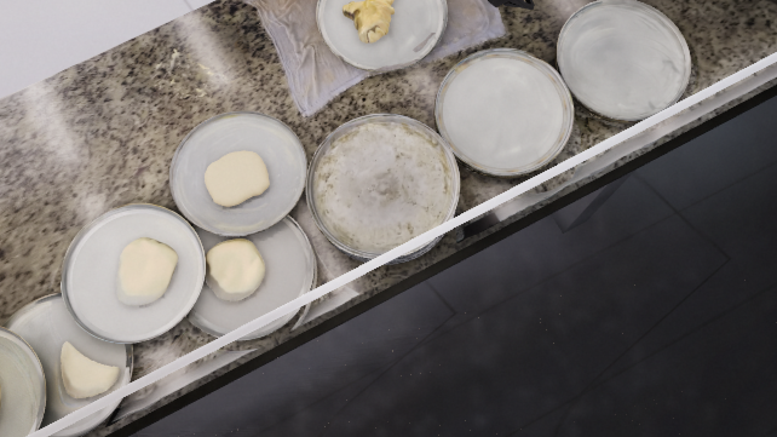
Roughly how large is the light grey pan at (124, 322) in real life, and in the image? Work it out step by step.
Actual span ≈ 35.2 cm
Edges: (79, 326), (185, 220)
Span in the image = sqrt((185 - 79)^2 + (326 - 220)^2) = 150 px
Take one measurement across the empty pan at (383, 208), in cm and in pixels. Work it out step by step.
Actual span ≈ 37.5 cm
Edges: (311, 215), (448, 145)
Span in the image = sqrt((448 - 311)^2 + (215 - 145)^2) = 154 px
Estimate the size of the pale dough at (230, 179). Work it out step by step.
Actual span ≈ 15.4 cm
Edges: (208, 190), (264, 164)
Span in the image = sqrt((264 - 208)^2 + (190 - 164)^2) = 62 px
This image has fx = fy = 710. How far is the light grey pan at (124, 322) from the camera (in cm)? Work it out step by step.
Distance from the camera = focal length * actual span / span in the image = 710 * 35.2 / 150 = 166.6 cm
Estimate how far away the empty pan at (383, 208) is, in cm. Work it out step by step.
Distance from the camera = focal length * actual span / span in the image = 710 * 37.5 / 154 = 172.9 cm
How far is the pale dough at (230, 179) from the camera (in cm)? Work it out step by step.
Distance from the camera = focal length * actual span / span in the image = 710 * 15.4 / 62 = 176.4 cm
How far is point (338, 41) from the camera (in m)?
1.888
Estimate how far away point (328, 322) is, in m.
1.698
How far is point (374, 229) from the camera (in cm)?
167.9
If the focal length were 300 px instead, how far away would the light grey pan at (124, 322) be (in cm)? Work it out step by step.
Distance from the camera = focal length * actual span / span in the image = 300 * 35.2 / 150 = 70.4 cm
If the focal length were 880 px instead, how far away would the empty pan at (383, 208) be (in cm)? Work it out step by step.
Distance from the camera = focal length * actual span / span in the image = 880 * 37.5 / 154 = 214.3 cm
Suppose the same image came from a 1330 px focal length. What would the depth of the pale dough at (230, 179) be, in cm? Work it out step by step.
Distance from the camera = focal length * actual span / span in the image = 1330 * 15.4 / 62 = 330.4 cm
